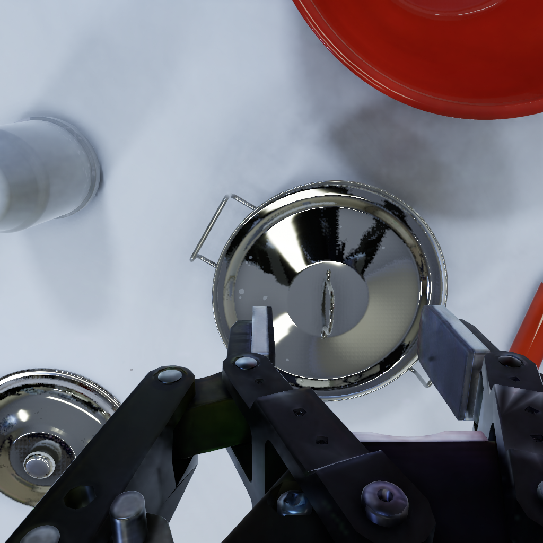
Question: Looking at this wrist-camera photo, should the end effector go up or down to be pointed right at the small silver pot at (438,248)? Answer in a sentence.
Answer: To face the small silver pot at (438,248) head-on, the arm should shift in its camera frame up.

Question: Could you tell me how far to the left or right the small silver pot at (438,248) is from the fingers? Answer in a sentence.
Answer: I need to move sideways to line up with the small silver pot at (438,248), and the move is 46 mm right.

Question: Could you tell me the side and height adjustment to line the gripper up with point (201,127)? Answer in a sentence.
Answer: To point right at point (201,127), I need to shift 55 mm left and 66 mm up.

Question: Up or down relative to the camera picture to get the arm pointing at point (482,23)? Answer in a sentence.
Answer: To aim directly at point (482,23), the end effector must shift, in its own camera frame, up.

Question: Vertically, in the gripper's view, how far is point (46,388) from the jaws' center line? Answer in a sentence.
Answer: Relative to where the jaws point in the wrist view, point (46,388) is 65 mm down.

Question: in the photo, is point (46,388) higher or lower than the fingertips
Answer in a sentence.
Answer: In the photo, point (46,388) appears lower than the fingertips.

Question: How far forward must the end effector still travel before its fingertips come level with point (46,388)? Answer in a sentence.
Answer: For the fingertips to be even with point (46,388), the arm must advance 69 mm.

